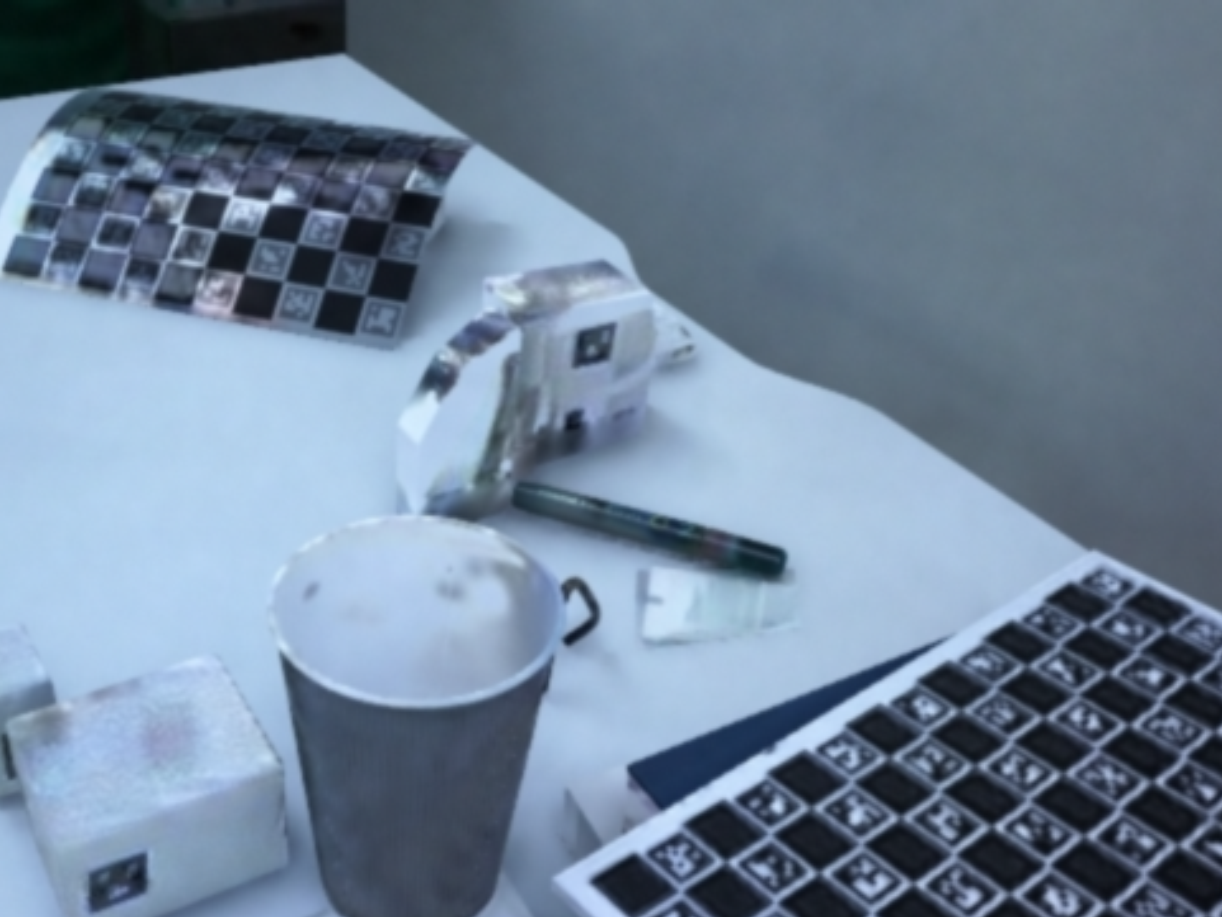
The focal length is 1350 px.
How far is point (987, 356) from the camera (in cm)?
120.1
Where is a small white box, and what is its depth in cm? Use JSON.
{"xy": [179, 740], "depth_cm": 49.6}
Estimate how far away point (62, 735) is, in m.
0.496
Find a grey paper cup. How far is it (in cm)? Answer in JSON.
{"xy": [438, 679], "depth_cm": 51.3}
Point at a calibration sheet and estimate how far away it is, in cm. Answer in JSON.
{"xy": [87, 179], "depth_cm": 92.4}
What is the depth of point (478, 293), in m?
0.917
